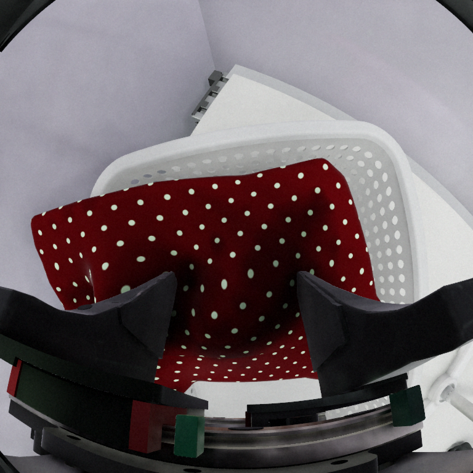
Query: Right or left: which way to slide the gripper toward pixel (419, 246)?
Result: right
Query: For this image, determine the depth of the white plastic basket at (391, 152). Give it in meters. Round it. Digits only.
Result: 0.15
Query: What lateral offset separates the white plastic basket at (391, 152) from the gripper's fingertips in meters? Round it.
Result: right: 0.13
Query: Along the line the hand is pointing, how far ahead of the fingertips does pixel (80, 89) lie in meters? Round it. Digits only.
Result: 0.09
Query: L/R offset to pixel (80, 89) from the tips in meters? Round it.
Result: left: 0.13
Query: lateral offset of pixel (405, 244) from the gripper fingers in meters? Round it.
Result: right: 0.14
Query: remaining TCP advance to pixel (405, 244) in meters? Round it. Digits only.
Result: 0.02
